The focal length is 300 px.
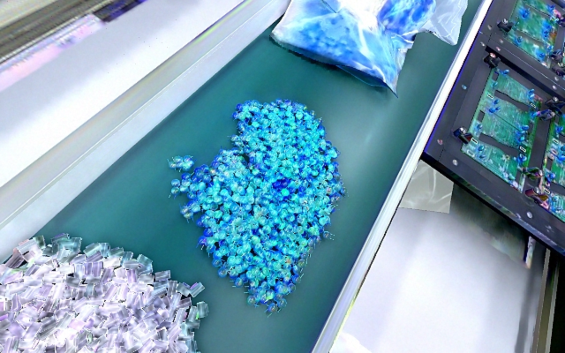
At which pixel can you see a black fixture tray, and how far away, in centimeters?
[519, 213], 31.5 centimeters

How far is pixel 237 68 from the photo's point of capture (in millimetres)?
294

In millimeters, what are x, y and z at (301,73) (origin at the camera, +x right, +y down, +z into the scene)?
(20, -108, 312)

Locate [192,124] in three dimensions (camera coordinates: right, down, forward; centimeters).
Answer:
(-7.8, -4.5, 25.8)

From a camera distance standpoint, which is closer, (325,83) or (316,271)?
(316,271)

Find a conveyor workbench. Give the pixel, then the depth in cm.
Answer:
(337,311), 22.8 cm

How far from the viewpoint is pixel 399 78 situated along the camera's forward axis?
0.347m

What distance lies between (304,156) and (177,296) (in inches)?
5.75

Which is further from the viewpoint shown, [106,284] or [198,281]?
[198,281]

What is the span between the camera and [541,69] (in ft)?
1.428

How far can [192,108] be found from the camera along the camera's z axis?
10.40 inches

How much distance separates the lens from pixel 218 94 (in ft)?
0.907

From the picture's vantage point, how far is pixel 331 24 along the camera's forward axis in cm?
30.6

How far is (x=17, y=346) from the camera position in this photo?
0.528ft

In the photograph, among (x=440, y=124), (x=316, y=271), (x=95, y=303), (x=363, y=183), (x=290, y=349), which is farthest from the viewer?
(x=440, y=124)

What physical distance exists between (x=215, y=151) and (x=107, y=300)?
131mm

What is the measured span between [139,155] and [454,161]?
1.020 feet

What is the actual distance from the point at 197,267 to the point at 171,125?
0.120m

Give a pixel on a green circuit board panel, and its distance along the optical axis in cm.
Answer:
[505,114], 38.3 cm

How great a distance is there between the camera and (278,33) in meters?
0.315
